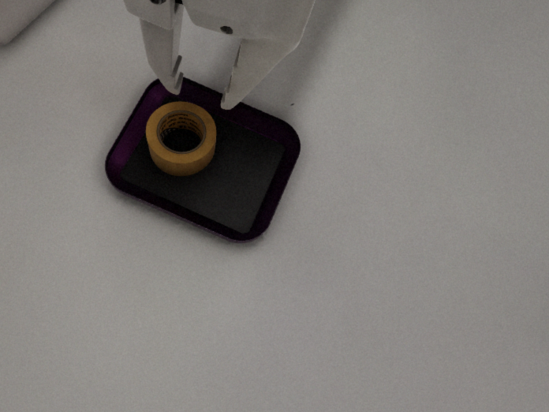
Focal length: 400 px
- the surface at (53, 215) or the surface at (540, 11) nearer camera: the surface at (53, 215)
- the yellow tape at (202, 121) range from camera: 24.1 centimeters
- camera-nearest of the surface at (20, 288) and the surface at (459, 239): the surface at (20, 288)
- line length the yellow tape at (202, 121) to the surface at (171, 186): 4.4 centimeters
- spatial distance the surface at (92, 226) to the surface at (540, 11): 39.2 centimeters
